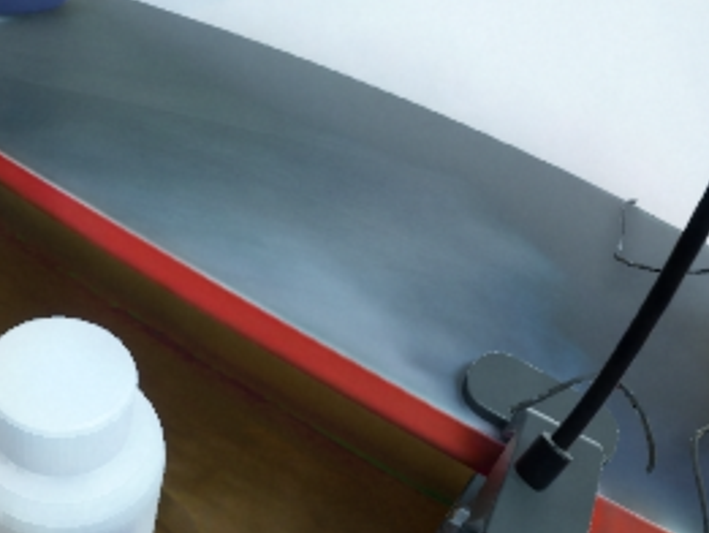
measured depth of point (110,422) = 139 millimetres.
point (74,338) depth estimate = 154 millimetres.
point (647,300) range from camera = 128 millimetres.
nearest to cam (point (699,218)|point (88,485)) = Point (699,218).
sensor-to-point (512,499) distance = 135 millimetres.
3D dist point (88,485) to point (512,499) = 104 millimetres.
point (36,422) depth estimate = 129 millimetres.
